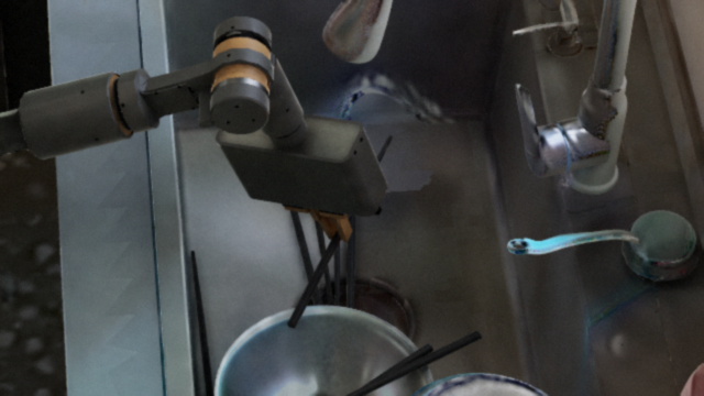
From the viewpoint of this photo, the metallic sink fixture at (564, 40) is 2.5 m away.
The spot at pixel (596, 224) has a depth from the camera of 2.4 m.
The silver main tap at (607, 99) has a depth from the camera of 2.4 m.
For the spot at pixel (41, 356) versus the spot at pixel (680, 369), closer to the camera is the spot at pixel (680, 369).
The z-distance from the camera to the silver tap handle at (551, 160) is 2.4 m.
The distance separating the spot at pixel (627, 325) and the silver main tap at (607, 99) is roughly 0.2 m.
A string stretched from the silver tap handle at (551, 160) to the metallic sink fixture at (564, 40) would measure 0.2 m.
